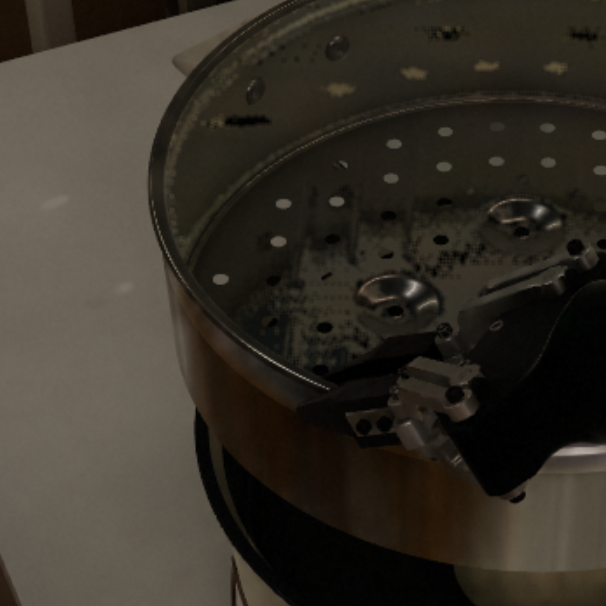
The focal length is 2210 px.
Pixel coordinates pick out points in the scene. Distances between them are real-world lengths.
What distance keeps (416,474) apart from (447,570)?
6.71 inches

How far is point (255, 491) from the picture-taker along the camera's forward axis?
96.9 centimetres

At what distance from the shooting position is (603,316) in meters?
0.649

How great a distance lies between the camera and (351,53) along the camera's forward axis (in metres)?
0.971

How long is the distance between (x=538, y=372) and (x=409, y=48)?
347mm

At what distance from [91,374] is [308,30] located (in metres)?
0.290

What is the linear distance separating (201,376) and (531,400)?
0.204 meters

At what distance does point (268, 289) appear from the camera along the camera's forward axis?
3.000 ft

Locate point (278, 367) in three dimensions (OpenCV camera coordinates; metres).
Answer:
(-0.009, 0.023, 0.770)

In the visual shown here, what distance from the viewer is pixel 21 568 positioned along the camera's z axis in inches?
42.04

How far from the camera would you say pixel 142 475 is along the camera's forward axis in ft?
3.642

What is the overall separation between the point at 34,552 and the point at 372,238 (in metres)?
0.259

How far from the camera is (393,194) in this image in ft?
3.142

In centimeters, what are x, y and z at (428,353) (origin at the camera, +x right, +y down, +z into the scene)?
(4.2, 1.7, 73.2)

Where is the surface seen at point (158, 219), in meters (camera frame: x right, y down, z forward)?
(-0.054, -0.031, 0.830)

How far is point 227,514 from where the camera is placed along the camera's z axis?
0.883 meters

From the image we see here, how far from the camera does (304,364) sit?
881 mm
